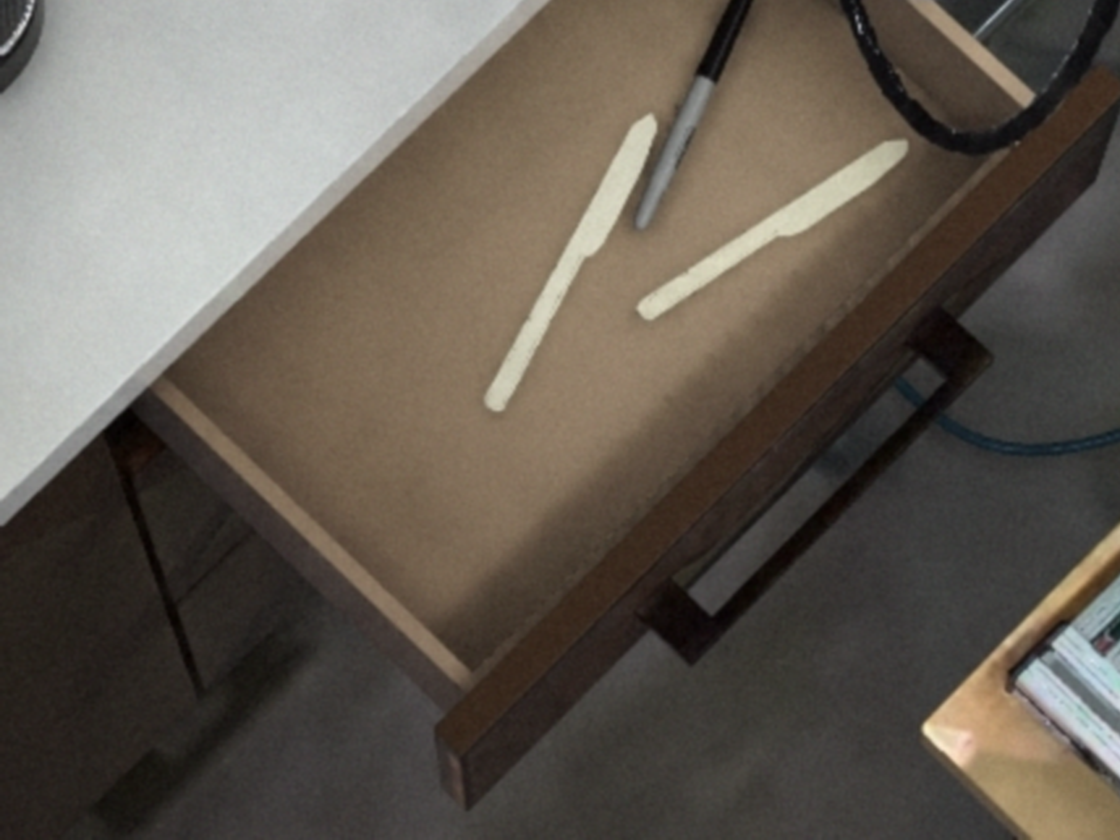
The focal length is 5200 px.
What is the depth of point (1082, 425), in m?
3.32
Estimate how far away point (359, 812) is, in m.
3.23
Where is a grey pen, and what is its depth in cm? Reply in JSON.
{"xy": [702, 87], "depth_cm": 262.6}
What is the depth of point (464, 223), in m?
2.61
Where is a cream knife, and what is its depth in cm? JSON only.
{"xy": [796, 213], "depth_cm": 262.1}
